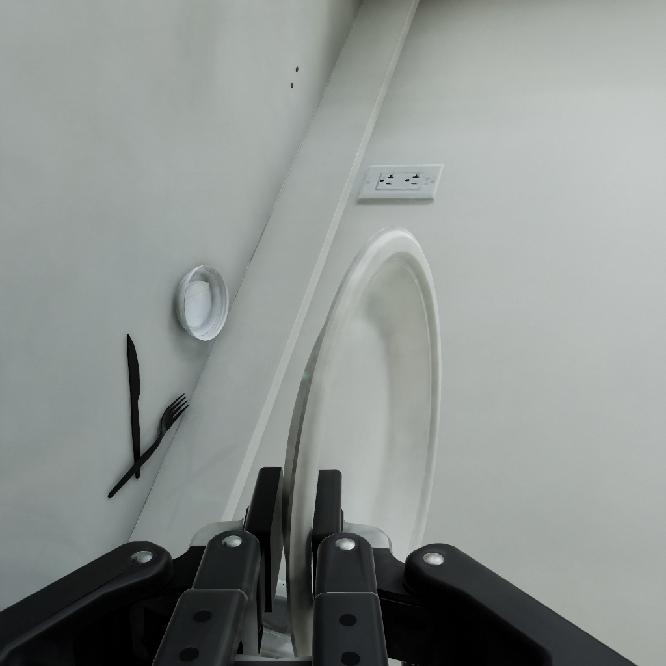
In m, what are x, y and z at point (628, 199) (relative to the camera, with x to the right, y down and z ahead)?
(0.368, -0.166, 0.786)

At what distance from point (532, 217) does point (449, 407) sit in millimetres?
288

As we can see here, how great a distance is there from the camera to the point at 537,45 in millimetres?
1003

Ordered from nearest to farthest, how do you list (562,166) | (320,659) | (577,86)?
(320,659)
(562,166)
(577,86)

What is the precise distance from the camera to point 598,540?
1.912 ft

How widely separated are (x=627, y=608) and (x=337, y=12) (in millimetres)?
995

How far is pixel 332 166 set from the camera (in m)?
0.95

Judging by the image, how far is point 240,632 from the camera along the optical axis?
0.11 m

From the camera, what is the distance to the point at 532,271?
76.8cm

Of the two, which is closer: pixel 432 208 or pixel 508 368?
pixel 508 368

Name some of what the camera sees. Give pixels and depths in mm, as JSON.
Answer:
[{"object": "black plastic fork", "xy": [166, 419], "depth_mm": 743}, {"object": "black plastic knife", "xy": [134, 408], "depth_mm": 691}]

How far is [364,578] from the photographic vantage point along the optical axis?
125 millimetres

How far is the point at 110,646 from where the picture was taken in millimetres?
137

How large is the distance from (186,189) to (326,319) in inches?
25.18

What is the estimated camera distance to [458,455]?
0.67 m

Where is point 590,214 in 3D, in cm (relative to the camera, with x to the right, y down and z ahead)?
(32.2, -14.8, 78.9)

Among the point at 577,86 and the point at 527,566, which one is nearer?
the point at 527,566

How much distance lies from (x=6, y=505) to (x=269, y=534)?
0.50 meters
